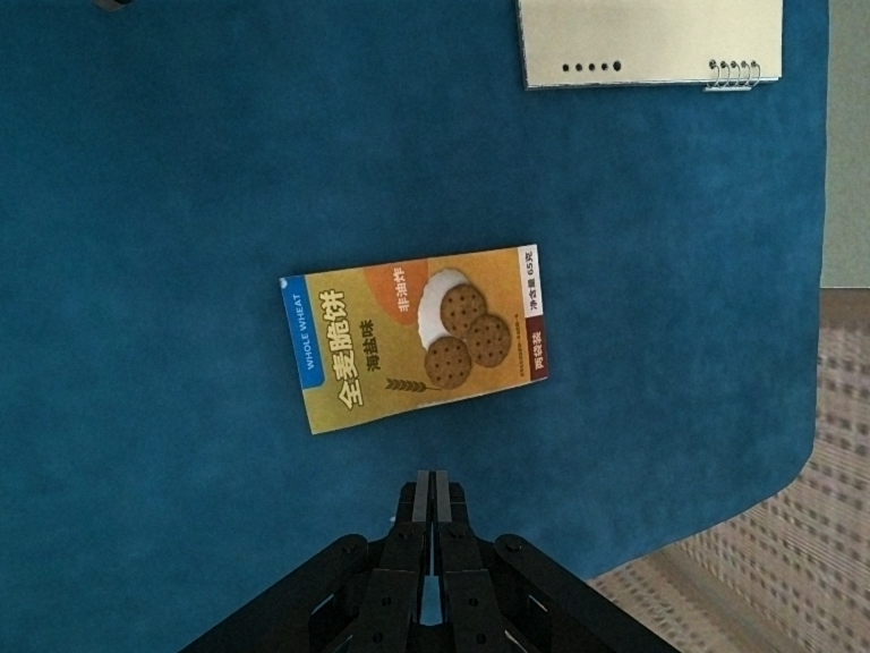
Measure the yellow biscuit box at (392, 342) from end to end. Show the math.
Actual size ≈ 15.0 cm
Endpoints: (295, 356), (543, 322)
Size in pixels = √((543 - 295)² + (356 - 322)²) = 250 px
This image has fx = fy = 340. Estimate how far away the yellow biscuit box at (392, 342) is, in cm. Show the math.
Distance = focal length · actual size / size in pixels = 340 · 15.0 / 250 = 20.4 cm
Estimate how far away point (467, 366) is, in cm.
21.0
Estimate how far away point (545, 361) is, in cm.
22.5
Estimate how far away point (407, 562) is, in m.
0.105
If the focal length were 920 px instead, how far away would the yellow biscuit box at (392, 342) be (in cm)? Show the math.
Distance = focal length · actual size / size in pixels = 920 · 15.0 / 250 = 55.2 cm
